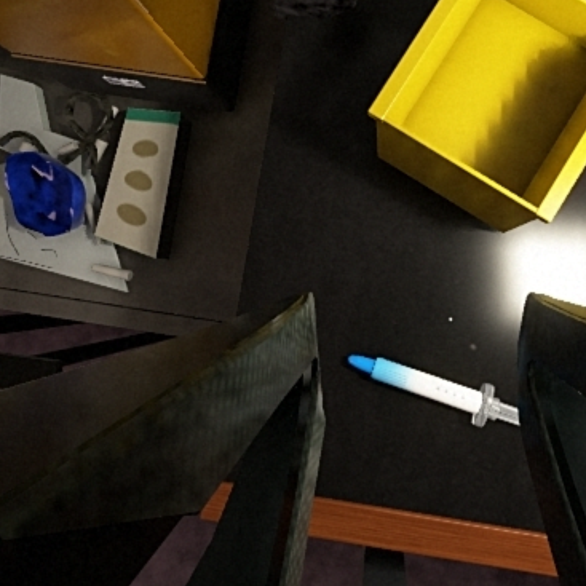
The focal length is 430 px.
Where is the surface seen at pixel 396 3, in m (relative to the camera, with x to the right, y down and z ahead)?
(0.079, -0.219, 0.299)

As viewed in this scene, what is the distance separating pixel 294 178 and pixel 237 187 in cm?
22.3

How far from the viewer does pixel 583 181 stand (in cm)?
27.3

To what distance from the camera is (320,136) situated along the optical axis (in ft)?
1.03

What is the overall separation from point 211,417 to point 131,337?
975mm

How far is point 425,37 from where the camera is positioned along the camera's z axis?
220 mm

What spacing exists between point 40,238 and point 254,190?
25.7cm

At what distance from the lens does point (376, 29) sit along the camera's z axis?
0.30 meters

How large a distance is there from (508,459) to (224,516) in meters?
0.29

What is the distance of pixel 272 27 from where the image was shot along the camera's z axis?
1.688 feet

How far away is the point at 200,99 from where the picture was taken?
0.50 m

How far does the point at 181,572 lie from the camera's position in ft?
3.91

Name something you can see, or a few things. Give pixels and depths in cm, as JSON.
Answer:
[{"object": "blue-and-white syringe", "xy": [384, 368], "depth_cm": 29.3}, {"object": "spotted card box", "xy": [144, 227], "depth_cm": 51.9}, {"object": "small yellow bin", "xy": [484, 128], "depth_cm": 28.4}]

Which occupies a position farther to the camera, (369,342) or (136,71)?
(136,71)

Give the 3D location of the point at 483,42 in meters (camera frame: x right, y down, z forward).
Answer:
(0.140, -0.186, 0.282)

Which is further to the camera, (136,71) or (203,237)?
(203,237)

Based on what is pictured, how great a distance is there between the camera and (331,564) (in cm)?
111.3

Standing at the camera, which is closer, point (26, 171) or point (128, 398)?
point (128, 398)
